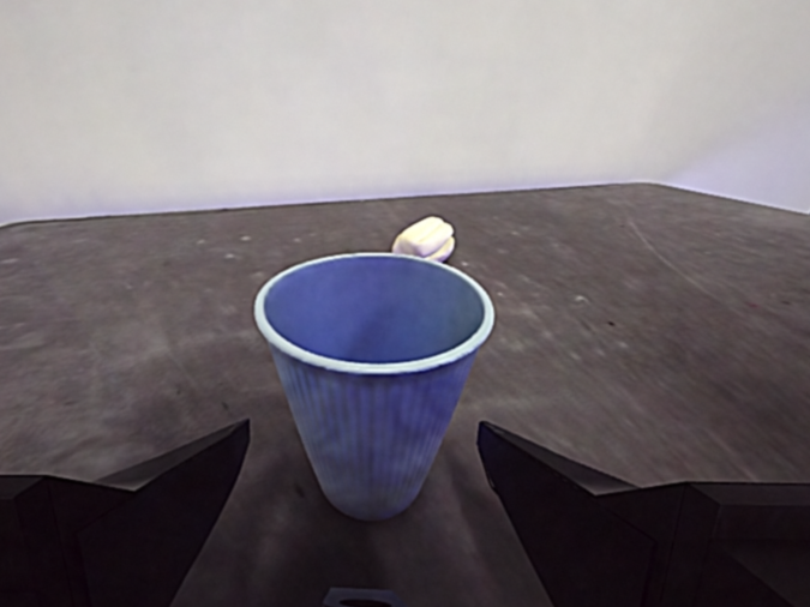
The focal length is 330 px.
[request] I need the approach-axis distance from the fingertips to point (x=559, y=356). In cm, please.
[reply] 13.0 cm
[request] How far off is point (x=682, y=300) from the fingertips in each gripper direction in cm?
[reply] right: 31.8 cm; up: 2.8 cm; forward: 21.0 cm
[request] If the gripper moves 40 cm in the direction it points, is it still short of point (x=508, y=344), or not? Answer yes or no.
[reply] no
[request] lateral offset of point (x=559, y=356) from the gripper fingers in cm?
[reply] right: 15.4 cm
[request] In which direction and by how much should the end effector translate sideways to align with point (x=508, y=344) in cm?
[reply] right: 12.0 cm
